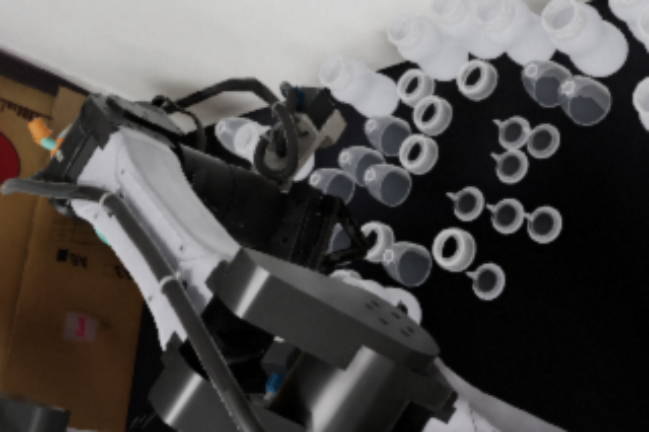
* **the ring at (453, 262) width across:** 4.5 cm
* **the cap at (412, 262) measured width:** 5.6 cm
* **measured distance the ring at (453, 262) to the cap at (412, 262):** 4.5 cm
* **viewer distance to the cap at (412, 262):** 90.7 cm
